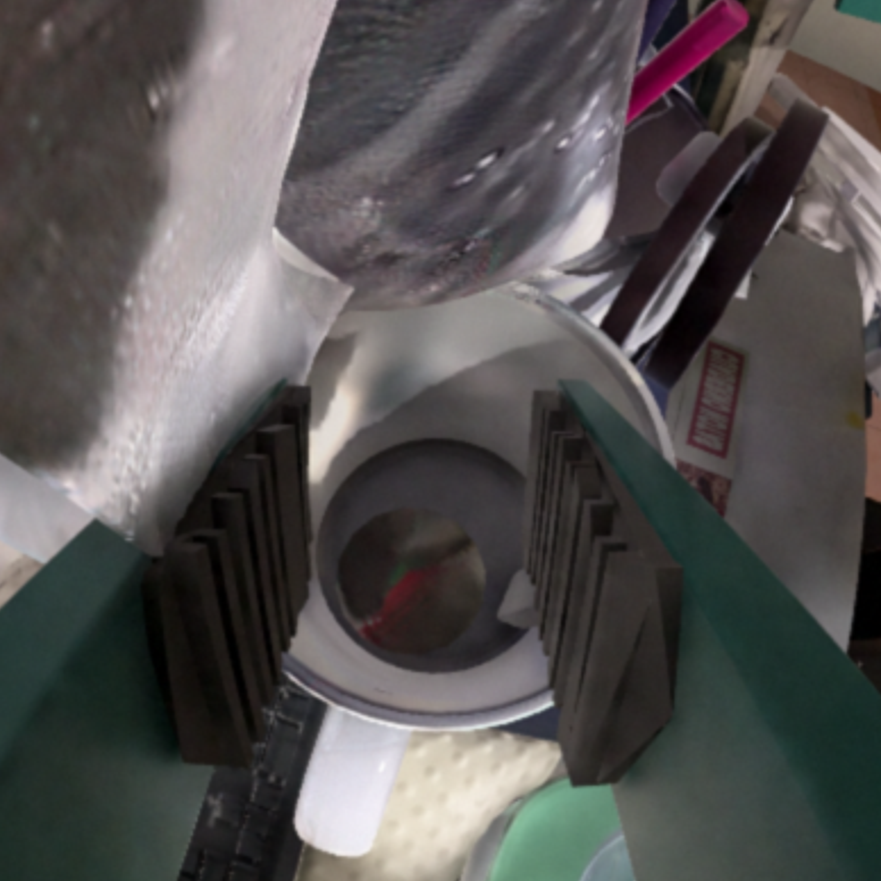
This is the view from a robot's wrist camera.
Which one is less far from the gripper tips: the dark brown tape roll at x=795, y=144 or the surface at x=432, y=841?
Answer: The dark brown tape roll at x=795, y=144 — that one's closer.
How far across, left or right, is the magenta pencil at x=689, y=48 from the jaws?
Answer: Roughly 0.050 meters to the right for the magenta pencil at x=689, y=48.
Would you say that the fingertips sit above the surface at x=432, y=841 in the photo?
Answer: Yes.
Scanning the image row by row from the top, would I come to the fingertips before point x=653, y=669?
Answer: Yes.
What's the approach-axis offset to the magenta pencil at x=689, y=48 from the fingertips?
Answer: Roughly 0.038 meters ahead of the tips.
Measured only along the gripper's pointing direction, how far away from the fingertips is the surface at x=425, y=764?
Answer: Looks like 0.173 meters.
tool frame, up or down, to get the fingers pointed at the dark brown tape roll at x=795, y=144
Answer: To aim directly at the dark brown tape roll at x=795, y=144, the end effector must shift, in its own frame, up.
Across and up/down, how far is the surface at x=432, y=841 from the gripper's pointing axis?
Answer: Aligning the claw with the surface at x=432, y=841 in the gripper's own frame takes 0.001 meters to the right and 0.334 meters down.
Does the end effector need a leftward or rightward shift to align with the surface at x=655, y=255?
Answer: Right!
